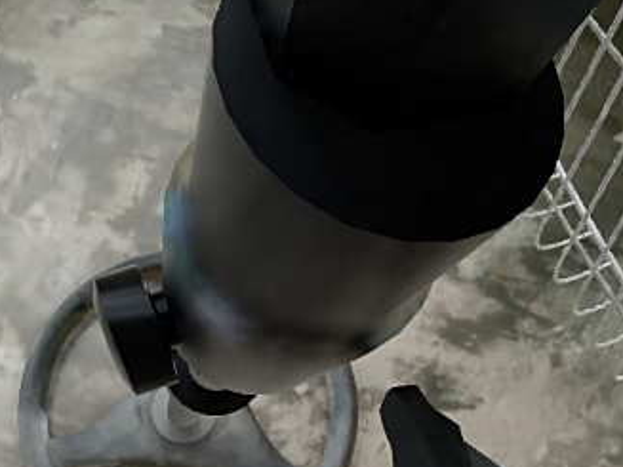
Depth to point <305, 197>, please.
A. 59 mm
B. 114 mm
A. 59 mm
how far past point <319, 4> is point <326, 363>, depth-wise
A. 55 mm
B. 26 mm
A. 55 mm
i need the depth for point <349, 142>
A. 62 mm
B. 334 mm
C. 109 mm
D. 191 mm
A. 62 mm
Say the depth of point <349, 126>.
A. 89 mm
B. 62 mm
B. 62 mm
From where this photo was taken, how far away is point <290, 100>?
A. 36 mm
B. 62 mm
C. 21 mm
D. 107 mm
B. 62 mm
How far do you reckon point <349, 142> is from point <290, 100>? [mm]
7 mm
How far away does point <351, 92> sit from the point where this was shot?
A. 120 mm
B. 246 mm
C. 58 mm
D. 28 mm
C. 58 mm
